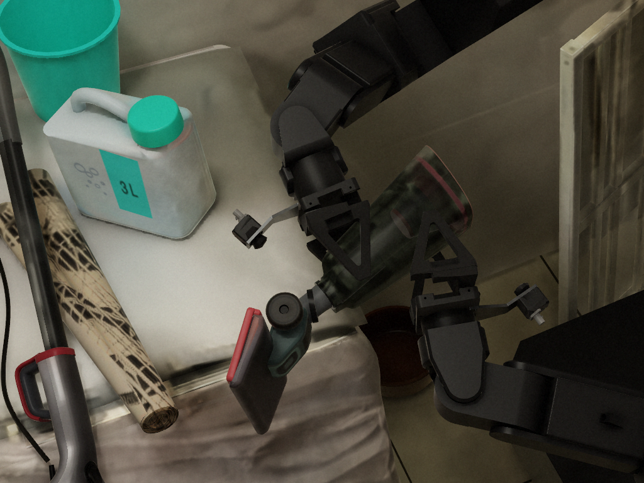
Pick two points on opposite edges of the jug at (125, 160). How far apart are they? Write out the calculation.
Physical span: about 20.7 cm
Edges: (49, 144), (212, 180)
Span in the image = sqrt((212 - 49)^2 + (180 - 144)^2) = 167 px
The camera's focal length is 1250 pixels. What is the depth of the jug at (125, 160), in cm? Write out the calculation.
Depth = focal length * physical span / span in the image = 1250 * 20.7 / 167 = 154.9 cm
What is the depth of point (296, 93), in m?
1.34
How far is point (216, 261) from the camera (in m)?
1.56
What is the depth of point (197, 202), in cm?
157.5
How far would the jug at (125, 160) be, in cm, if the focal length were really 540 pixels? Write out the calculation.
Depth = focal length * physical span / span in the image = 540 * 20.7 / 167 = 66.9 cm
